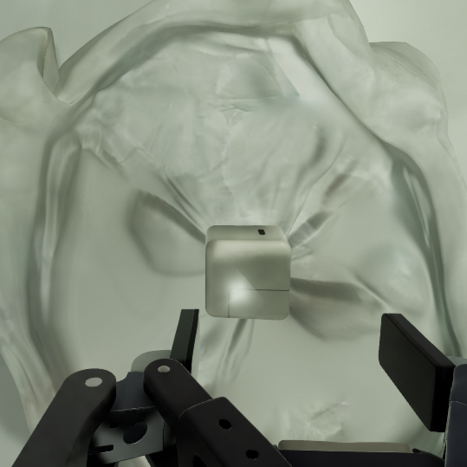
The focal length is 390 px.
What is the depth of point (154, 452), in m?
0.107
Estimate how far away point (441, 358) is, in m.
0.122
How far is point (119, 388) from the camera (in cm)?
11.0
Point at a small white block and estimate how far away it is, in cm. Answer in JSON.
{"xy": [242, 261], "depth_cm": 19.9}
